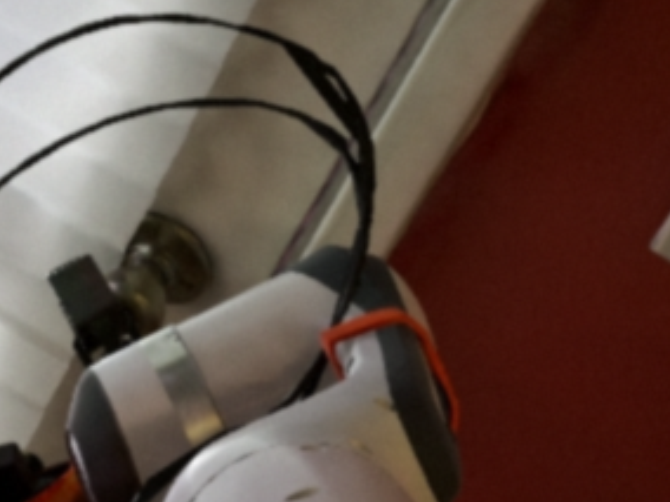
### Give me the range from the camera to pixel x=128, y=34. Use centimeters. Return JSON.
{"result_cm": 184}

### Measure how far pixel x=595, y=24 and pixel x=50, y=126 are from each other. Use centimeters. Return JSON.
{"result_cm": 34}

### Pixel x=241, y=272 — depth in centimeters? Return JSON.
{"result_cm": 194}

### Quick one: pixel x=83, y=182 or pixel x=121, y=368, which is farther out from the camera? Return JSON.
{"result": "pixel x=83, y=182"}

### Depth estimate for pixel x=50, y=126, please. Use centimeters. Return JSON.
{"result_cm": 190}

